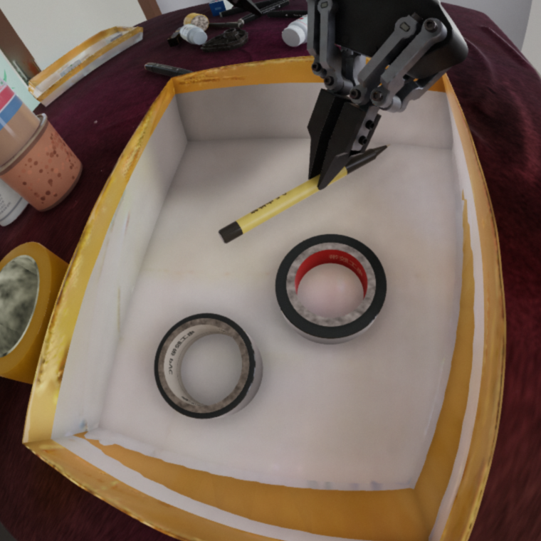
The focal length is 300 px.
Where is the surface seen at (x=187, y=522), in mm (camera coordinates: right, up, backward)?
(-34, -114, -96)

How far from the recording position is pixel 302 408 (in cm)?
14.9

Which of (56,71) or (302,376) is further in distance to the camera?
(56,71)

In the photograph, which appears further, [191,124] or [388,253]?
[191,124]

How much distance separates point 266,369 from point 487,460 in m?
0.124

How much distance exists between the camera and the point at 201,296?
0.613 ft

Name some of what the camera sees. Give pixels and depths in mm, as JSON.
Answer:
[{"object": "yellow pen", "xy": [297, 192], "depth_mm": 177}, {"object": "orange-brown container", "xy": [50, 164], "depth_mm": 233}]

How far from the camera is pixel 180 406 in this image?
137 millimetres

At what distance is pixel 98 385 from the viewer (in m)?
0.164

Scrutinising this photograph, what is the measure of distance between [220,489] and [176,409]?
0.050 meters

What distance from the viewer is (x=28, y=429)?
11.0 cm

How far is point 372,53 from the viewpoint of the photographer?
0.367ft

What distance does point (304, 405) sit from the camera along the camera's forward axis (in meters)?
0.149

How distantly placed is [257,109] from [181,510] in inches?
10.99

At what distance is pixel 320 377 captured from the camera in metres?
0.154

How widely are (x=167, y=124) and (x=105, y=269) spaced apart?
13.8 cm

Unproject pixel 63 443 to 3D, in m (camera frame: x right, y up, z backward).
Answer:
(-0.119, -0.105, -0.125)

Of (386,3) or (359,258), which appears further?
(359,258)
